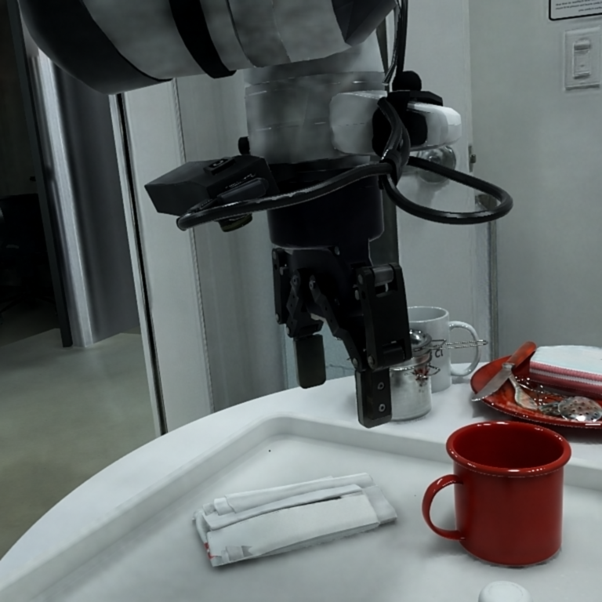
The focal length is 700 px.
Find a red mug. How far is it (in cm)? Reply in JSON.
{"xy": [504, 529], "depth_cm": 50.8}
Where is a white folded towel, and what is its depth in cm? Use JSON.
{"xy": [278, 523], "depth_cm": 57.3}
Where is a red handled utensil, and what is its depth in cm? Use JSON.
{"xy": [528, 345], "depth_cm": 93.8}
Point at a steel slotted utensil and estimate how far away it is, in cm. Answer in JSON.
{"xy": [578, 411], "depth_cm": 76.2}
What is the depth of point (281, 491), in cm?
63.2
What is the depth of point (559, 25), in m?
1.469
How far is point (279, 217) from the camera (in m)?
0.430
